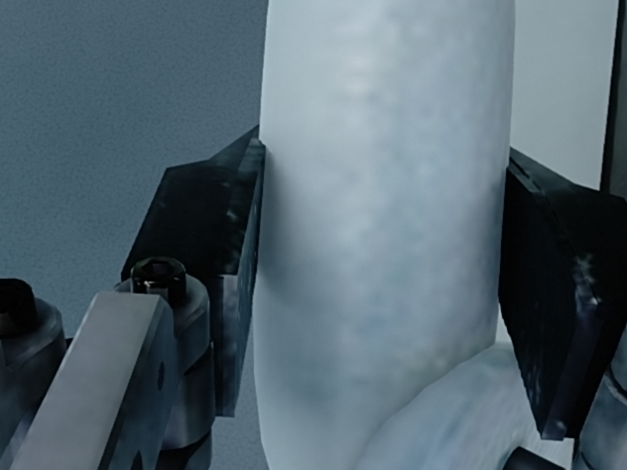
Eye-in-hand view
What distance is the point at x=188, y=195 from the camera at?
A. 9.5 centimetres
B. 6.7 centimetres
A
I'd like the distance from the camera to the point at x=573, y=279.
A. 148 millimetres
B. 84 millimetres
B
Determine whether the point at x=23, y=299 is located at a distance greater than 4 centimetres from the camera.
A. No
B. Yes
B
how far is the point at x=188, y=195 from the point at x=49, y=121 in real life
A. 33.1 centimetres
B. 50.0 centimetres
A
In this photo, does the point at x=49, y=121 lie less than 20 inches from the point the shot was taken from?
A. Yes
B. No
A
